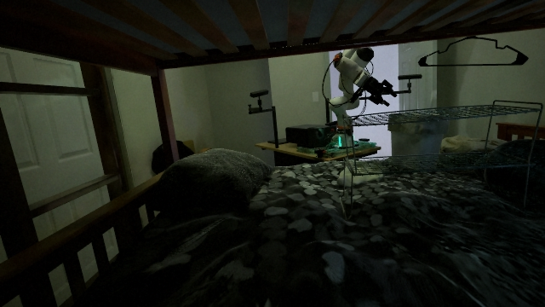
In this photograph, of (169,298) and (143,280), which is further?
(143,280)

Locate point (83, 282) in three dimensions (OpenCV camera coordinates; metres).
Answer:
(-0.518, 0.353, 0.708)

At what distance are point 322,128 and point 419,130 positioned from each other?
0.904 metres

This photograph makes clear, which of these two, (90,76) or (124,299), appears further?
(90,76)

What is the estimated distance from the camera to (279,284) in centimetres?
62.2

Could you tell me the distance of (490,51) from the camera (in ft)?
6.480

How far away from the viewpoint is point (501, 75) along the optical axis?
6.235ft

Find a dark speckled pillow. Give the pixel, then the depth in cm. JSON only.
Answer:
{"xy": [184, 176], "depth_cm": 107.8}

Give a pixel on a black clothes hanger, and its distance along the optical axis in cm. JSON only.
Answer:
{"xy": [519, 61], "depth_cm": 108.4}

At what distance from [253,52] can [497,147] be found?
1.063 meters

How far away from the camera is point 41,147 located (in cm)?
144.9

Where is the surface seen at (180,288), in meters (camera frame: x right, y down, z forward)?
(-0.225, 0.331, 0.635)

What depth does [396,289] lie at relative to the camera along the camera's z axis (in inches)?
22.90

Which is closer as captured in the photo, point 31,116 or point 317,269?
point 317,269

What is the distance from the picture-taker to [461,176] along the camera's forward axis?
1244mm

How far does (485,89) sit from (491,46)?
31.5 cm

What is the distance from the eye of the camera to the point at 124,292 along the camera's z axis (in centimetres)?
64.7

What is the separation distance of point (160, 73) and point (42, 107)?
2.744 feet

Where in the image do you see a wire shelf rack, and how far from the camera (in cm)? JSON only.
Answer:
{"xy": [494, 166], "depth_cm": 84.2}

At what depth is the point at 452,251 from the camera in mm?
685
